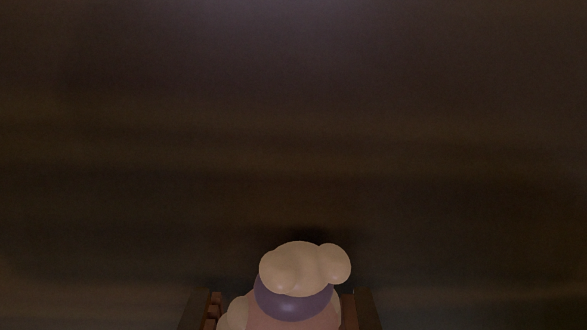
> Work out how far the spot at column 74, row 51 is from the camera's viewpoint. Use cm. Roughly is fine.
approx. 6 cm
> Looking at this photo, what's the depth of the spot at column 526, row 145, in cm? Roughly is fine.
approx. 7 cm
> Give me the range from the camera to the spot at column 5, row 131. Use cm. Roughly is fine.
approx. 7 cm
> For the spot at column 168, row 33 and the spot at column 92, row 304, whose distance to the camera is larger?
the spot at column 92, row 304
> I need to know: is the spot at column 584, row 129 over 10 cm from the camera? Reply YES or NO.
NO
